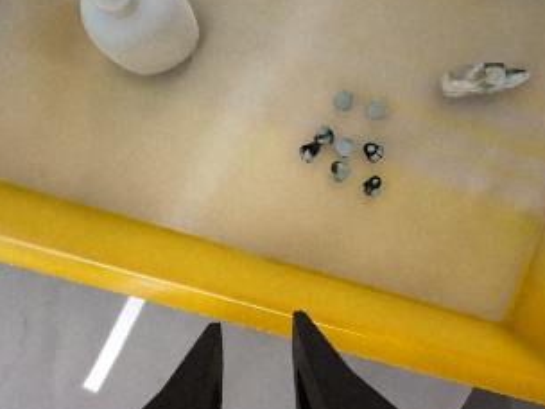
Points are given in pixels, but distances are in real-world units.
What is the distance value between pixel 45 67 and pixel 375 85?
0.183 meters

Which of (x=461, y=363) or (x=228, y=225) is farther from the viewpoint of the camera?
(x=228, y=225)

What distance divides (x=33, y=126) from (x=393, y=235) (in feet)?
0.702

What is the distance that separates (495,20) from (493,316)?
178 mm

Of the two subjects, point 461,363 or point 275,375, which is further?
point 275,375

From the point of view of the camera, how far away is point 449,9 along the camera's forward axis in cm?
23.9

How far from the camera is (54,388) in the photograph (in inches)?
9.70

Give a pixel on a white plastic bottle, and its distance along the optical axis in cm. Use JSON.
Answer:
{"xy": [137, 33], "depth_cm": 17.6}

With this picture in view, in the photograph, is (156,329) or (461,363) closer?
(461,363)

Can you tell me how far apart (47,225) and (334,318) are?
0.143 meters

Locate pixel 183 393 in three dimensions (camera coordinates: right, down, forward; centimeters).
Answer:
(-1.6, 3.5, 7.5)

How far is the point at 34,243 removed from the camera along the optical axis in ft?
0.583

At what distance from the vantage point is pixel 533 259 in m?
0.250

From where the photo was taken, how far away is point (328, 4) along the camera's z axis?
23.6 centimetres

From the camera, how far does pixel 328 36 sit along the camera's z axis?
23.7 cm

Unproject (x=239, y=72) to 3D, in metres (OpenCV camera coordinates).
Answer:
(-0.018, -0.073, 0.236)

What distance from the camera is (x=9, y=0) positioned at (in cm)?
22.8

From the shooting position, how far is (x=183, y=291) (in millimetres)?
181
